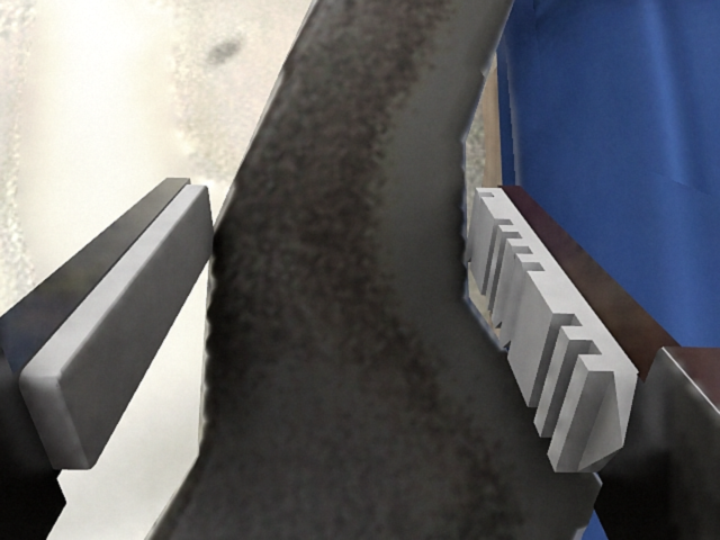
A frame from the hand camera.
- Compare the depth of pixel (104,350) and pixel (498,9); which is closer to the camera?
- pixel (104,350)
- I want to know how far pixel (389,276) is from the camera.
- 7.7 cm
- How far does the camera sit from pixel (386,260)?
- 7.7 cm
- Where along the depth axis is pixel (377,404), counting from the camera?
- 7.3 cm
